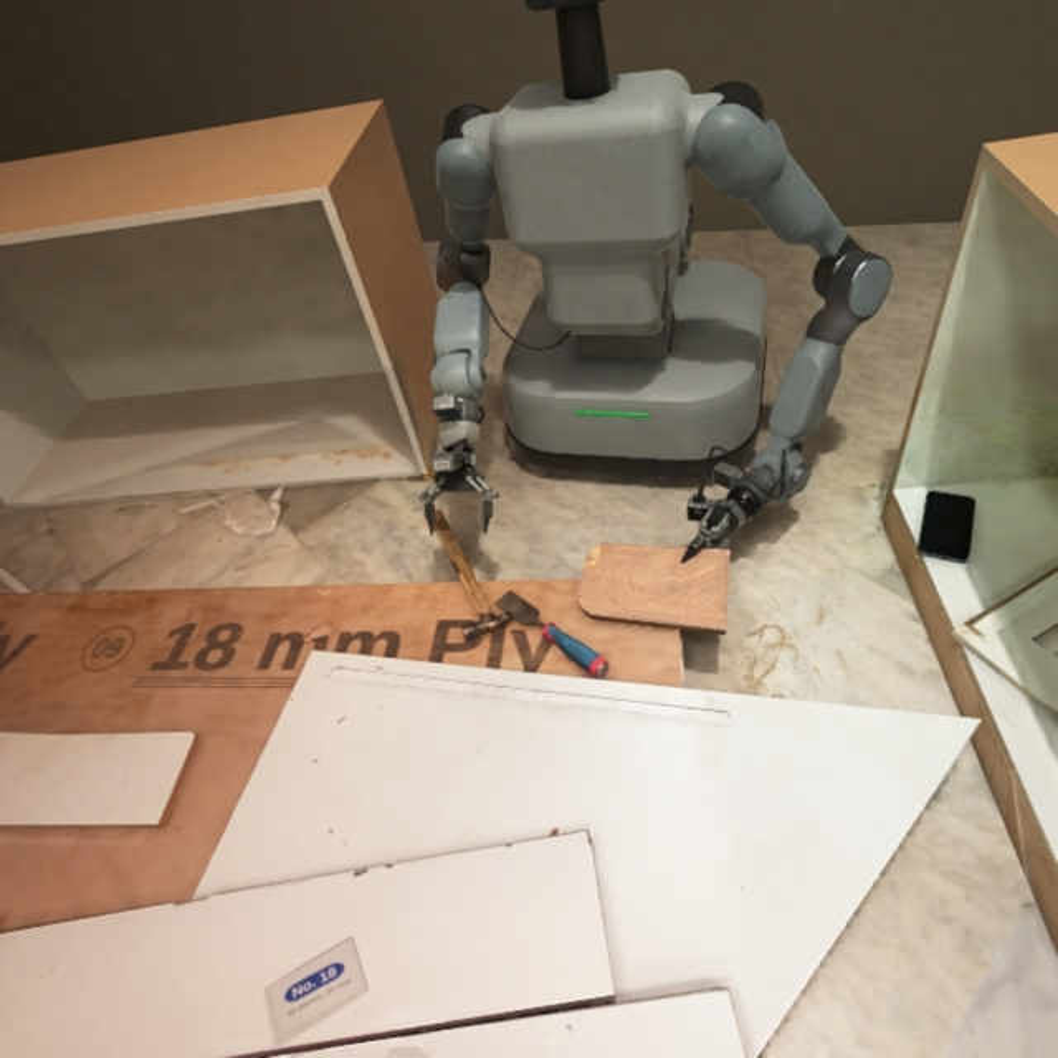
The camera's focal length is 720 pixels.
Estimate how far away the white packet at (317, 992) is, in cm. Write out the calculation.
Actual span ≈ 6.7 cm
Opposite edges: (302, 965), (328, 1011)
Span in the image = √((328 − 302)² + (1011 − 965)²) = 53 px
Distance from the camera = focal length × actual span / span in the image = 720 × 6.7 / 53 = 91.0 cm
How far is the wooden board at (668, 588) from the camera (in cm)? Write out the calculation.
Actual span ≈ 25.1 cm
Opposite edges: (580, 583), (727, 592)
Span in the image = √((727 − 580)² + (592 − 583)²) = 147 px
Distance from the camera = focal length × actual span / span in the image = 720 × 25.1 / 147 = 122.9 cm
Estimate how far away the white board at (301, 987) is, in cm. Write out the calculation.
Actual span ≈ 20.8 cm
Opposite edges: (284, 883), (312, 1047)
Span in the image = √((312 − 284)² + (1047 − 883)²) = 166 px
Distance from the camera = focal length × actual span / span in the image = 720 × 20.8 / 166 = 90.2 cm
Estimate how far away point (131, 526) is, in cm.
183.4
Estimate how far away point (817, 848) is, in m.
0.919
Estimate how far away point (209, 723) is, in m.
1.224
